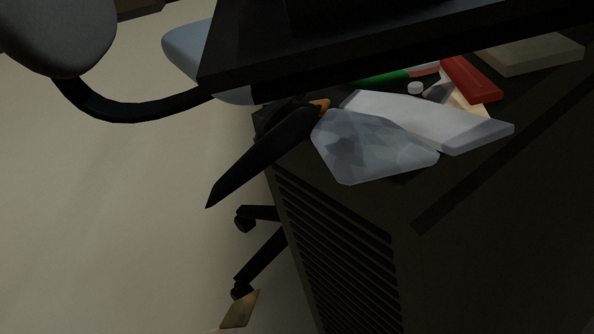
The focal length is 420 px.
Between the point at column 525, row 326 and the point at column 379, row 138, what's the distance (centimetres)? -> Around 40.7 centimetres, point to point.
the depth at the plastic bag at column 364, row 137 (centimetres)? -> The camera is 32.1 centimetres from the plastic bag at column 364, row 137.
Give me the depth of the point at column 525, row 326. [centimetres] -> Maybe 55.2 centimetres.
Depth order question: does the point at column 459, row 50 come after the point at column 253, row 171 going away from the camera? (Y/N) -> N
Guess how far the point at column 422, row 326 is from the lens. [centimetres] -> The camera is 37.0 centimetres from the point at column 422, row 326.
